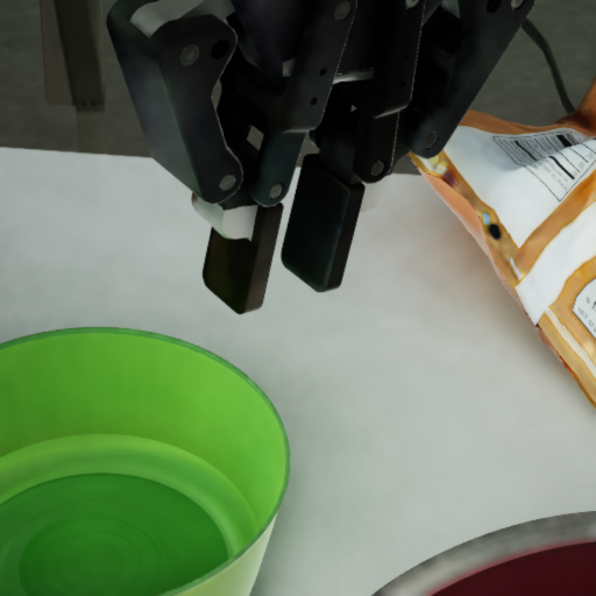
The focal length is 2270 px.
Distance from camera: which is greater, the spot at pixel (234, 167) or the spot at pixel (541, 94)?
The spot at pixel (541, 94).
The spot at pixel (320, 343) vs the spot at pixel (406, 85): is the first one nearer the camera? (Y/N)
N.
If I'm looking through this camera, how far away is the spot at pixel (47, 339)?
70.6 cm.
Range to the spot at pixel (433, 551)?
69.9 cm.
